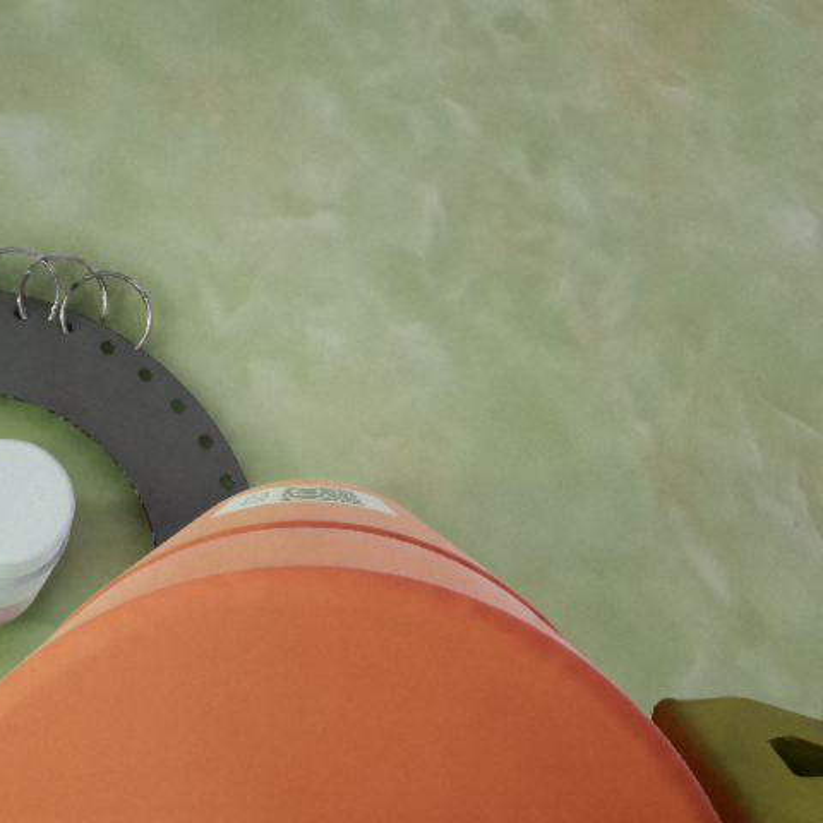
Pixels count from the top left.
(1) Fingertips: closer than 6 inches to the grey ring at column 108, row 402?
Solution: No.
